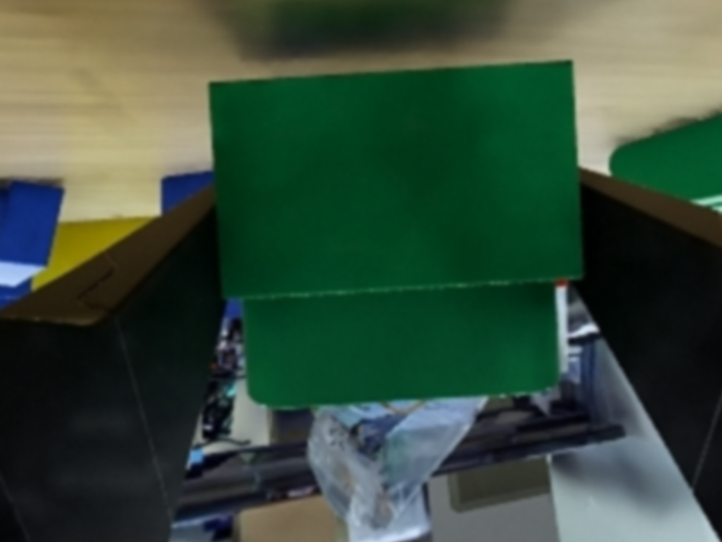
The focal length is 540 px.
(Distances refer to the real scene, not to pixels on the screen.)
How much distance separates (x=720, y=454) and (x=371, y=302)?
5.1 cm

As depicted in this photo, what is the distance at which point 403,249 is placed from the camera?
9.5 cm

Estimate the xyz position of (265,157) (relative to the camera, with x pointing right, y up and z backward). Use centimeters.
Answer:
(-1.7, 2.0, -9.0)

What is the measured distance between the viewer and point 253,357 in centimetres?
10.2

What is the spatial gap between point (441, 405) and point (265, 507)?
1.823ft

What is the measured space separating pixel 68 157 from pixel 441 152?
5.71 inches

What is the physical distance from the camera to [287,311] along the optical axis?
9.8cm

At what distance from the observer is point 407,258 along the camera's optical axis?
95 mm

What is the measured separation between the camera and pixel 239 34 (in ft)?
0.332

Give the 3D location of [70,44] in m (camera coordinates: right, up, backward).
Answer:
(-0.059, 0.046, -0.098)

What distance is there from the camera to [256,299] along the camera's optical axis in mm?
99

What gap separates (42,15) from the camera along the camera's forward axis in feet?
0.283

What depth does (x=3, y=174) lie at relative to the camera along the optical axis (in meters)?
0.191

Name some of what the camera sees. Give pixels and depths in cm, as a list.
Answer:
- green block [379, 263]: 9.5 cm
